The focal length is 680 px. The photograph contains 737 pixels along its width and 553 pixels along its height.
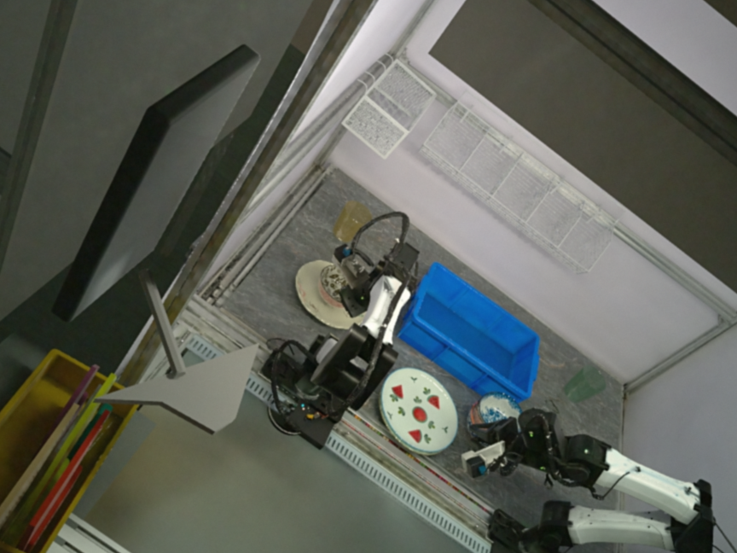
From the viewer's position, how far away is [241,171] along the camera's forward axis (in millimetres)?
858

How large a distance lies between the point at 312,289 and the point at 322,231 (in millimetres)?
225

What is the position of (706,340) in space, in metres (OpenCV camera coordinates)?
(0.966, 0.181, 1.956)

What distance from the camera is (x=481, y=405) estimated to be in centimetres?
162.8

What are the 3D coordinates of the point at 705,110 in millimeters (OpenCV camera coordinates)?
(317, -157, 641)

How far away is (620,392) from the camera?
208.8 cm

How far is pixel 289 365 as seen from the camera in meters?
1.44

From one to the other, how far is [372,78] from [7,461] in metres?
1.11

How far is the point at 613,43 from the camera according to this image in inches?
25.24

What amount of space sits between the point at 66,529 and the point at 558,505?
3.121 feet

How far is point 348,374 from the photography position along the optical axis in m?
1.11

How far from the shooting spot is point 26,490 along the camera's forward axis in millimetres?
992

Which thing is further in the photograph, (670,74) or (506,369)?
(506,369)

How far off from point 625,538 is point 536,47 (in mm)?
1074

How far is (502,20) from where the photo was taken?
2.186ft

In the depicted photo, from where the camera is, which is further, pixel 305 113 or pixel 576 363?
pixel 576 363

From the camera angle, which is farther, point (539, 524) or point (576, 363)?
point (576, 363)
